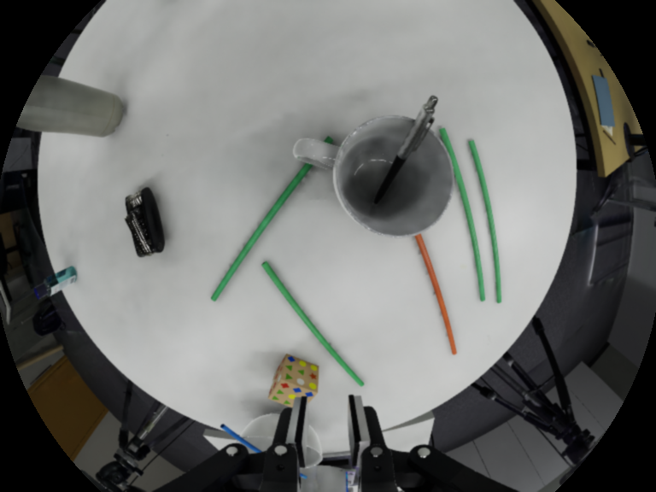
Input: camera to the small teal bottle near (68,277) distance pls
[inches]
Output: 9.9in
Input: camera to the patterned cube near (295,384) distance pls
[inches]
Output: 10.2in
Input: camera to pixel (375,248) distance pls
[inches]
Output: 10.5in
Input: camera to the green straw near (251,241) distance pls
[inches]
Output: 10.0in
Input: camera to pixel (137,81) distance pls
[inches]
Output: 7.7in
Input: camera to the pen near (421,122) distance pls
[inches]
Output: 5.2in
